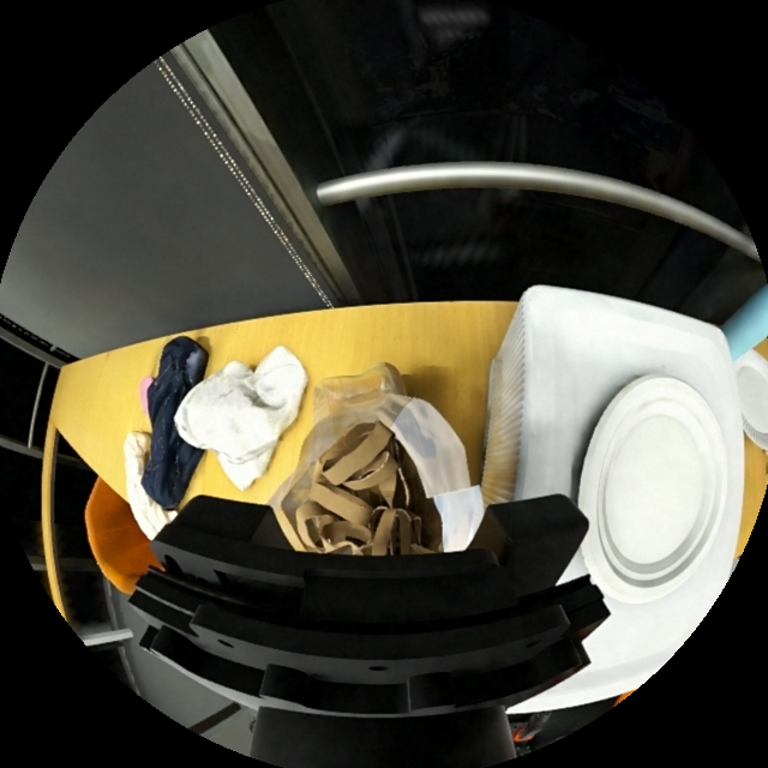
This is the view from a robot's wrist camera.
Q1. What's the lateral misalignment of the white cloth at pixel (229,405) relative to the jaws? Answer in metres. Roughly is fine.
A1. Left by 0.22m.

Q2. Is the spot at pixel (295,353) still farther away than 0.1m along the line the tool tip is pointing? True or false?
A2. True.

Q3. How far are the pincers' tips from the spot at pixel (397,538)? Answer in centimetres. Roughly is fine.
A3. 4cm.

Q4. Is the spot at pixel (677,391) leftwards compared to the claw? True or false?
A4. False.

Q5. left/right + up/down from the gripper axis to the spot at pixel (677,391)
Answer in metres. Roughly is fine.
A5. Right by 0.23m and up by 0.09m.

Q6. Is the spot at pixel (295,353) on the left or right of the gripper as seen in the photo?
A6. Left.

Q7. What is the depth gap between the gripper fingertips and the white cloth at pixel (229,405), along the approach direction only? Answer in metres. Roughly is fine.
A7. 0.23m.

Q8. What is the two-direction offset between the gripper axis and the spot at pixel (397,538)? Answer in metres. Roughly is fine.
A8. Right by 0.01m and down by 0.03m.

